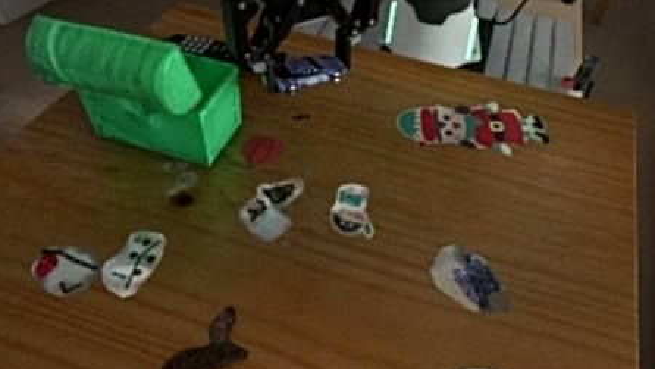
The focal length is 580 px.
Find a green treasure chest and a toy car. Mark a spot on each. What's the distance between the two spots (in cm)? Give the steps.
Green treasure chest: at (190, 102), depth ≈ 49.7 cm
Toy car: at (316, 68), depth ≈ 54.0 cm
Gap across the image ≈ 11.0 cm
Depth gap = 54.0 - 49.7 = 4.3 cm
Total distance = sqrt(gap across the image^2 + depth gap^2) = sqrt(11.0^2 + 4.3^2) = 11.8 cm
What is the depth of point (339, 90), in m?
0.670
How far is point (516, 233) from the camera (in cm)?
52.7
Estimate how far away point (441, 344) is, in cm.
44.0
